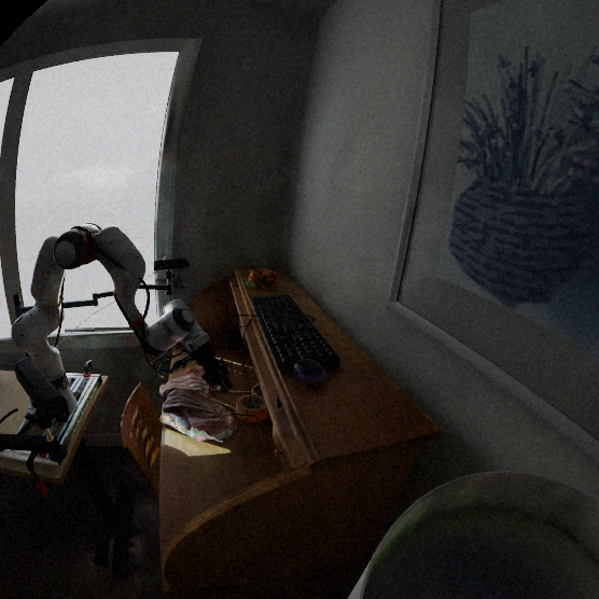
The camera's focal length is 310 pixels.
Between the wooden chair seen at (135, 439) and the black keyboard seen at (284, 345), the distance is 72.9 centimetres.
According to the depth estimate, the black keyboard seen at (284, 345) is 66.4 centimetres from the camera.
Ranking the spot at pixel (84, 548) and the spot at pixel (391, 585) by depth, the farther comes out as the spot at pixel (84, 548).
